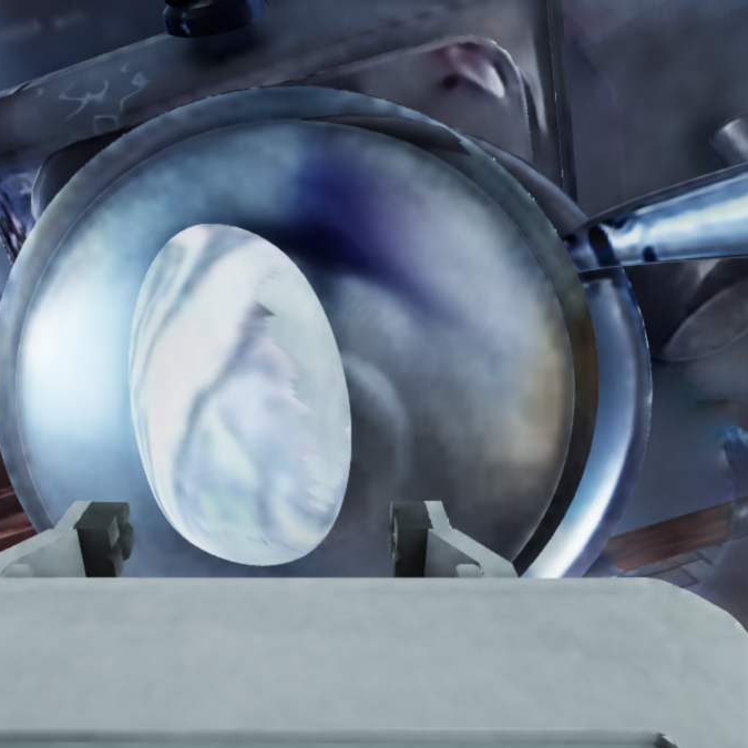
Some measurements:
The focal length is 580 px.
Q: From the camera, how far is the point at (297, 465)? Report lengths in mm.
A: 176 millimeters
Q: How far would my fingertips travel in a straight line to get to the point at (441, 283)? Report lengths in mm.
A: 110 millimeters
Q: Are the gripper and the point at (297, 465) aligned to within 34 millimeters?
A: yes
